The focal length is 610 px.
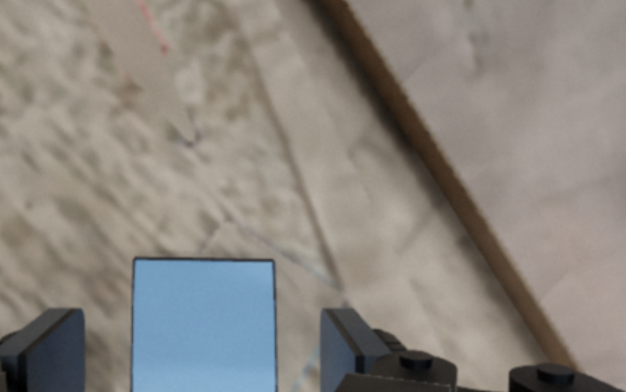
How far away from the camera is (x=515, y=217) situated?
0.145 metres

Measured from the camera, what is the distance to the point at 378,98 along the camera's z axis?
0.157m

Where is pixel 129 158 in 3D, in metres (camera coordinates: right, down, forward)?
(-0.046, -0.009, 0.151)

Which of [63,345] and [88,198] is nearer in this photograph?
[63,345]

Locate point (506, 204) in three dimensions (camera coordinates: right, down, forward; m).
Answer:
(0.043, 0.002, 0.144)

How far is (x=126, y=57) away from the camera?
0.149 meters

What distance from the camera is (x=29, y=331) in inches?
4.34

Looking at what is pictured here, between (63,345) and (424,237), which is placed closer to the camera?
(63,345)

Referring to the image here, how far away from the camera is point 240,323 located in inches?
6.06

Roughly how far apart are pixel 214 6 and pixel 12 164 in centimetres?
6.5

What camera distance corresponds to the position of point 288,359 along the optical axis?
15.8 cm

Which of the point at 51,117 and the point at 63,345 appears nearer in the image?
the point at 63,345

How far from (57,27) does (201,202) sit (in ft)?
0.187

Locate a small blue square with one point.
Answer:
(196, 304)

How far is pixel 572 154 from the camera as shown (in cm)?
14.6

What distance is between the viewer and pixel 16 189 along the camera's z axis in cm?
14.7

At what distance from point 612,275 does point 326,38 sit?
8.5cm

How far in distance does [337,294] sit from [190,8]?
0.081 metres
